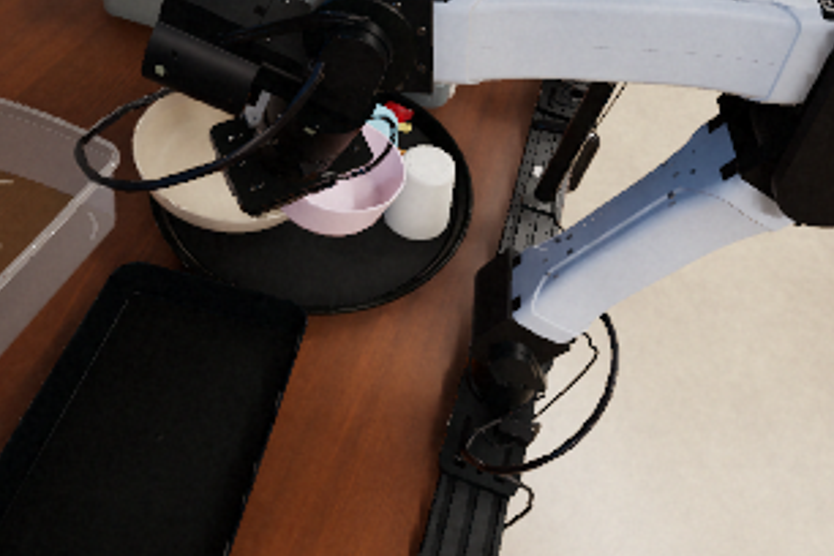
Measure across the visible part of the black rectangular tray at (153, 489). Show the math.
Physical span ≈ 18.6 cm
Opposite edges: (27, 409), (253, 484)
Apparent span = sqrt((253 - 27)^2 + (484 - 409)^2) = 238 px
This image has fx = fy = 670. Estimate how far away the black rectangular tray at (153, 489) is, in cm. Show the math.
Depth = focal length * physical span / apparent span = 670 * 18.6 / 238 = 52.4 cm
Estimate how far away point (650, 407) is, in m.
1.48
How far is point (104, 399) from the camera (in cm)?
57.0
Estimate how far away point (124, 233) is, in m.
0.69
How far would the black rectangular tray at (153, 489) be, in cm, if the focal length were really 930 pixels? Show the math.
Depth = focal length * physical span / apparent span = 930 * 18.6 / 238 = 72.7 cm
